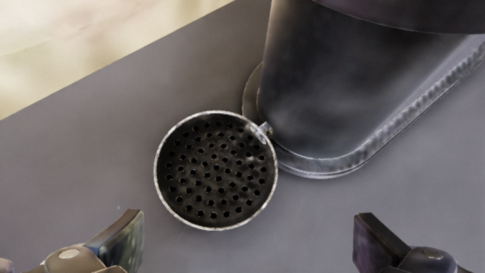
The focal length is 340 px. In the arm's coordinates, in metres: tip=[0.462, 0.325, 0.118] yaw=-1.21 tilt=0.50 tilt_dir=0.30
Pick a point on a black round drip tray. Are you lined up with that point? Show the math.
Black round drip tray: pixel (237, 161)
Where the gripper would land: (240, 246)
Error right in the picture ≈ -0.004 m
Error up in the picture ≈ 0.058 m
Picture right, in the arm's axes = (cos(yaw), sin(yaw)) = (cos(-1.21), sin(-1.21)) = (0.353, -0.936)
Picture up, in the arm's axes = (-sin(yaw), cos(yaw)) = (0.936, 0.353)
Move = error right × picture right + error up × picture up = -0.004 × (0.353, -0.936) + 0.058 × (0.936, 0.353) = (0.053, 0.024) m
Goal = tip + move = (0.462, 0.325) + (0.053, 0.024) = (0.515, 0.349) m
Length of the move = √(0.053² + 0.024²) = 0.058 m
Lined up (within 0.02 m)? 0.058 ≥ 0.02, so no
